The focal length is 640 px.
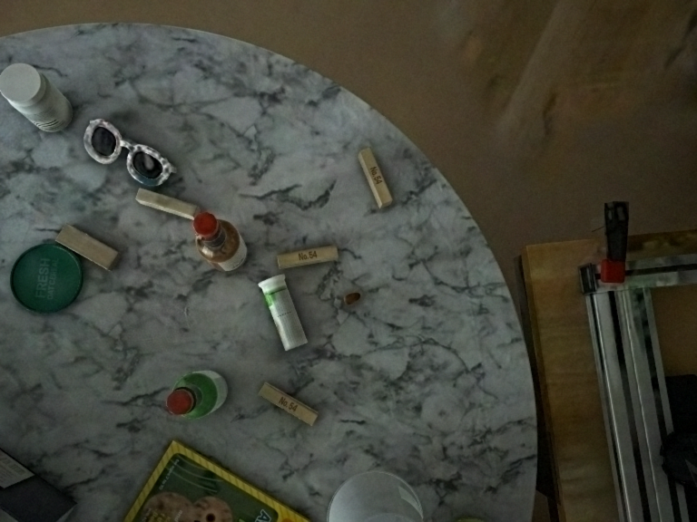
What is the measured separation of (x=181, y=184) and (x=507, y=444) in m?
0.519

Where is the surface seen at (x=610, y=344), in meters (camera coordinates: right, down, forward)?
(0.333, 0.107, 0.814)

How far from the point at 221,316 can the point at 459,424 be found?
32.1cm

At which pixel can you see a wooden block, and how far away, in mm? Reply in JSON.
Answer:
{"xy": [142, 193], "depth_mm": 777}

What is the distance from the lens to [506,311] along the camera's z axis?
0.811m

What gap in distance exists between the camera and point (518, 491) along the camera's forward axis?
78.1 centimetres

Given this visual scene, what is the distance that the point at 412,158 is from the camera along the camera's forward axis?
2.730 ft

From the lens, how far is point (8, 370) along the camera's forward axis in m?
0.762

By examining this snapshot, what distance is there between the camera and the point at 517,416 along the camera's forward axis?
31.24 inches

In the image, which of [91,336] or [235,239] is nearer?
[235,239]

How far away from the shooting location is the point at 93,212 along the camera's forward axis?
2.609 feet

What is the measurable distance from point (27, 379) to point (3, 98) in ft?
1.160

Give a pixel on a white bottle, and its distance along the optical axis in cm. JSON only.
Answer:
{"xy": [55, 109], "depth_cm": 76.2}

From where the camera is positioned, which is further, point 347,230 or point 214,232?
point 347,230

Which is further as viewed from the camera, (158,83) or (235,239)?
(158,83)

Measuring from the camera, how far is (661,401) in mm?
800

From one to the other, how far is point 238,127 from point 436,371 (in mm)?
398

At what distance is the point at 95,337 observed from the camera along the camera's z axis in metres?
0.774

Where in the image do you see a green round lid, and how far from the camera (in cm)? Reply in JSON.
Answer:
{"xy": [54, 275], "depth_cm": 77.6}

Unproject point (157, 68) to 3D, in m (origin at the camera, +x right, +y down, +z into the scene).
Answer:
(-0.247, -0.249, 0.827)
